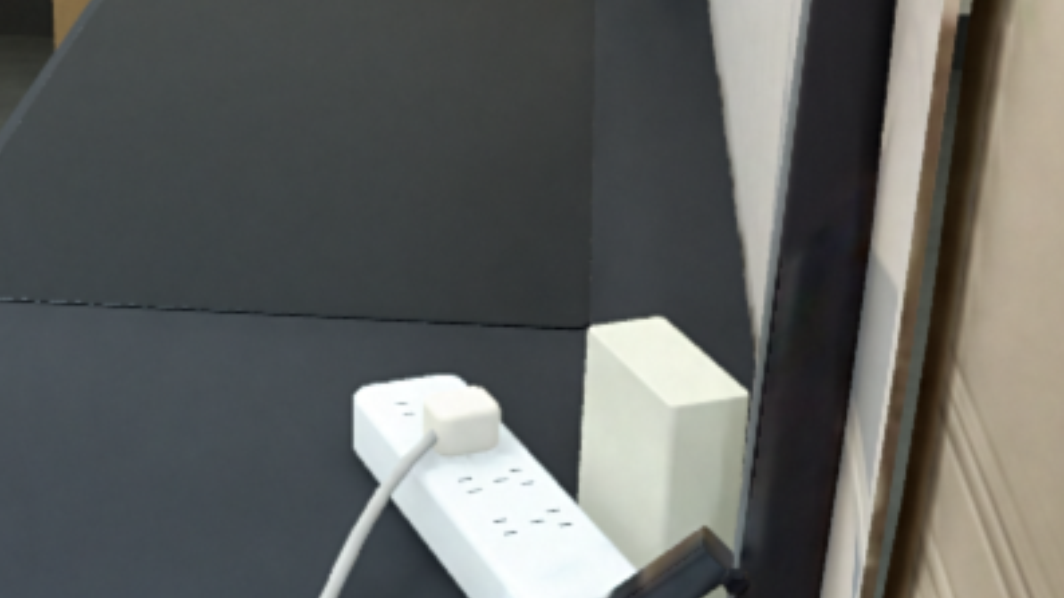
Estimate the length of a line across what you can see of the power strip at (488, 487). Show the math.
True size ≈ 6.7 cm
Edges: (423, 539), (530, 455)
Apparent size = √((530 - 423)² + (539 - 455)²) = 136 px
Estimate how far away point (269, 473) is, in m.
1.21
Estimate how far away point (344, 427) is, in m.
1.26
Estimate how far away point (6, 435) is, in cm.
125.2
